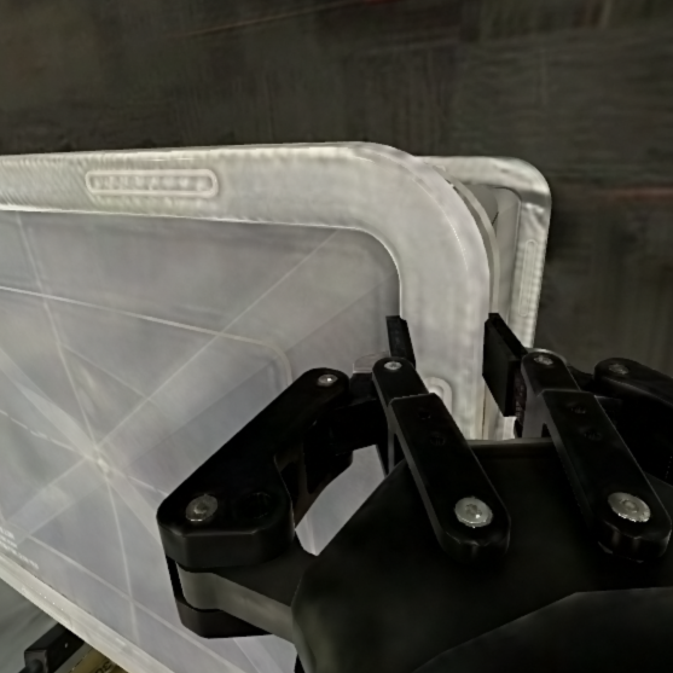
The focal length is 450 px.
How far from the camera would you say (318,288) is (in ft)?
0.611

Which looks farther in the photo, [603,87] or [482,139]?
[482,139]

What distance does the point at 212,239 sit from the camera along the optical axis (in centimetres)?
20.8

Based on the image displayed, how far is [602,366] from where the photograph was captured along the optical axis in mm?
119

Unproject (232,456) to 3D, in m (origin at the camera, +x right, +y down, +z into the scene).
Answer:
(-0.021, 0.024, 0.097)

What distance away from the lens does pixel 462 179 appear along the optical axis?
1.515 feet

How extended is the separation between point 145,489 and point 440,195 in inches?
12.30

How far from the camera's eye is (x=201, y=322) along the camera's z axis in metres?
0.232

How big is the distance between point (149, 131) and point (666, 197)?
104.0 cm

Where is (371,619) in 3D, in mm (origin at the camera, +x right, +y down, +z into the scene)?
(5, 40, 67)

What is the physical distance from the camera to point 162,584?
386 mm

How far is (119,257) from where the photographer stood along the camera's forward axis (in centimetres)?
24.9

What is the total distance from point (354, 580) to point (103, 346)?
0.269 m

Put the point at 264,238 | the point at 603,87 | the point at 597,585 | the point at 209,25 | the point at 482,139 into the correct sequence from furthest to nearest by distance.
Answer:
1. the point at 209,25
2. the point at 482,139
3. the point at 603,87
4. the point at 264,238
5. the point at 597,585

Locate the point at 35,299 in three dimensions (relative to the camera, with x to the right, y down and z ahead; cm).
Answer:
(-20.0, -2.7, 31.4)

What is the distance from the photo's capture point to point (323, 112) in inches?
32.26

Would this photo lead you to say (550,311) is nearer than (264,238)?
No

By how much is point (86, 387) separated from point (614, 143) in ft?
2.443

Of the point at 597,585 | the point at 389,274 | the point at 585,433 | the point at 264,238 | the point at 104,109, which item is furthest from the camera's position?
the point at 104,109

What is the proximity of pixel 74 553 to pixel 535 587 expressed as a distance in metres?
0.505

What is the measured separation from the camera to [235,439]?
0.335ft

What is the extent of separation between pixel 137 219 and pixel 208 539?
19.3 centimetres

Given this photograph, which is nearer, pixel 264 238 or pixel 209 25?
pixel 264 238
